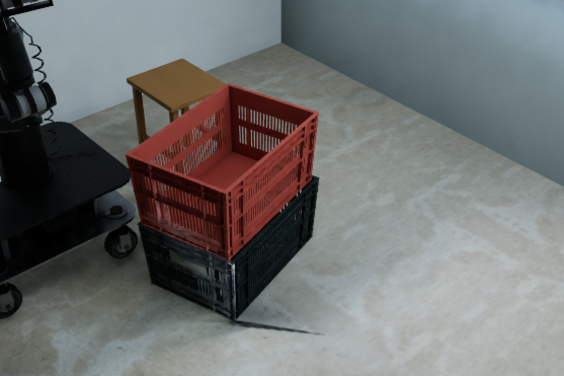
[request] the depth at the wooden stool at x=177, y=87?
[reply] The z-distance from the camera to the wooden stool at x=177, y=87 is 3.34 m.
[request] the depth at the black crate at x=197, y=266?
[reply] The z-distance from the camera to the black crate at x=197, y=266 is 2.79 m.
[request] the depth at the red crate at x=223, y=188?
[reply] The z-distance from the camera to the red crate at x=223, y=188 is 3.01 m.
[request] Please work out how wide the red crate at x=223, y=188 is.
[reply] The red crate at x=223, y=188 measures 0.68 m across.
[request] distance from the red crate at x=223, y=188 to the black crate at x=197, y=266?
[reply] The distance separating the red crate at x=223, y=188 and the black crate at x=197, y=266 is roughly 0.36 m.
